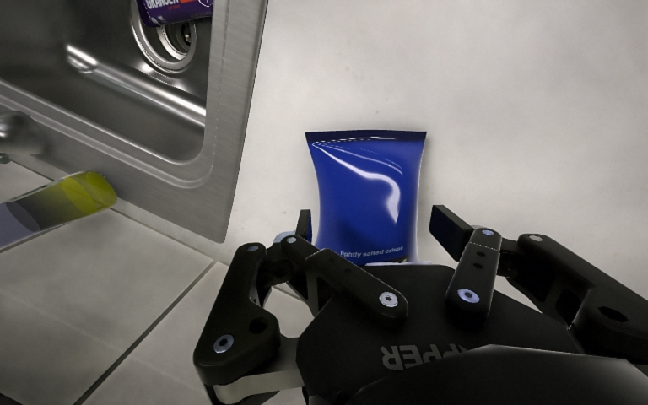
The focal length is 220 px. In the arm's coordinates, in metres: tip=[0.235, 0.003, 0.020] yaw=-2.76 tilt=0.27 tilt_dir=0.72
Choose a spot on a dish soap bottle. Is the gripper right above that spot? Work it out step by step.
Dish soap bottle: at (71, 197)
Where the gripper would land: (368, 203)
Gap right in the image ≈ -0.376 m
Gap up in the image ≈ -0.029 m (measured in the arm's xy plane; from this camera angle, the point appears above the landing spot)
Image right, in the arm's axes = (cos(yaw), sin(yaw)) = (cos(-2.76), sin(-2.76)) = (-0.928, -0.372)
Image up, in the arm's axes = (-sin(yaw), cos(yaw)) = (0.372, -0.928)
Move = gap right × image right + gap up × image up = -0.376 × (-0.928, -0.372) + (-0.029) × (0.372, -0.928) = (0.338, 0.167) m
Target = tip + move = (0.235, 0.003) + (0.338, 0.167) = (0.573, 0.170) m
Length of the move = √(0.338² + 0.167²) = 0.377 m
Lined up (within 0.02 m)? 0.377 ≥ 0.02, so no
